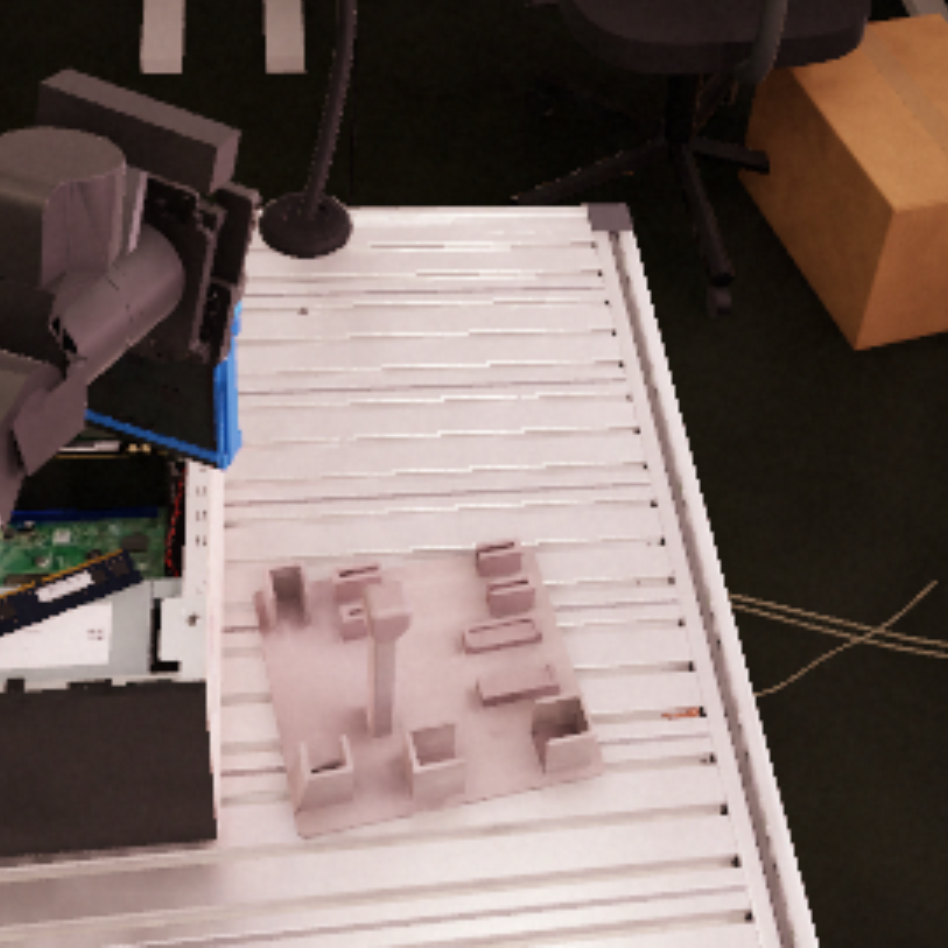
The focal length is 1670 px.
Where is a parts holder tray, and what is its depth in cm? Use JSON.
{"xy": [348, 655], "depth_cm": 122.0}
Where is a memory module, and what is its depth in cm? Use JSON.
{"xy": [8, 617], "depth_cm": 102.2}
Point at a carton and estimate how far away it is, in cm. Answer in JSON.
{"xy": [928, 232], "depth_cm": 256.9}
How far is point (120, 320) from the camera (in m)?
0.786
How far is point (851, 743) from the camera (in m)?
2.171
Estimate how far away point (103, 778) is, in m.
1.033
